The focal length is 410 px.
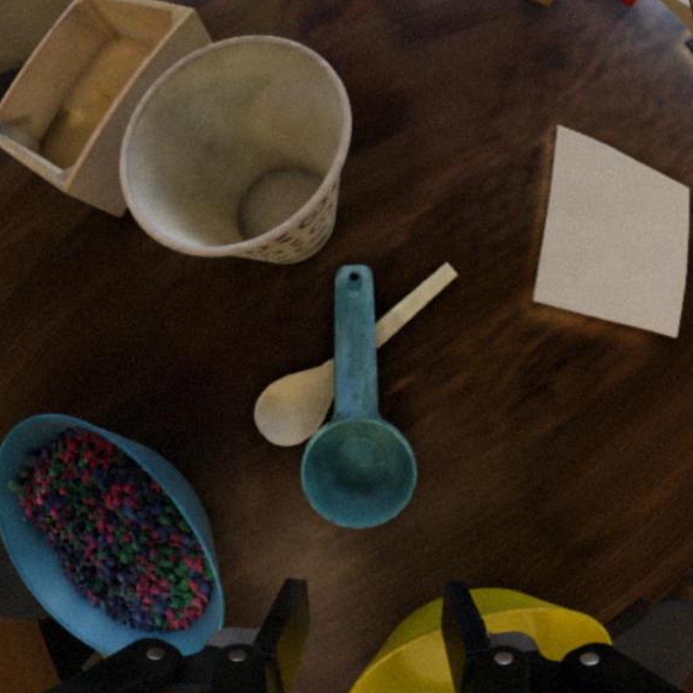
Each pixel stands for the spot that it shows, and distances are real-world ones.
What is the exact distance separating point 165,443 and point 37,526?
0.13m

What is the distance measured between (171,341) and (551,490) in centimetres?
26.3

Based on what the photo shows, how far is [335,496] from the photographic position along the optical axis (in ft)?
0.74

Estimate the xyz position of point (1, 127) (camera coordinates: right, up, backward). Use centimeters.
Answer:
(-25.8, 15.0, -19.0)

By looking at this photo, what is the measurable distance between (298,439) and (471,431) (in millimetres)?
102

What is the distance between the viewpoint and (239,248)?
0.403 feet

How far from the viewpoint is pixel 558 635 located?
21.4 centimetres

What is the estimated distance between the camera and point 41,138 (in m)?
0.24

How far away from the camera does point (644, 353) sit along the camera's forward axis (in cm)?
22.4

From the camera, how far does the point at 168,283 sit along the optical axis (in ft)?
0.79

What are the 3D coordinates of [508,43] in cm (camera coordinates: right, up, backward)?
(11.3, 21.9, -21.9)

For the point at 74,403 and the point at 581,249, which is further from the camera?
the point at 74,403

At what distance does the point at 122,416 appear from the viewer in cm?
24.6

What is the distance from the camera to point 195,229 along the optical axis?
0.548 feet

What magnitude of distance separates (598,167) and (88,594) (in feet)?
1.51
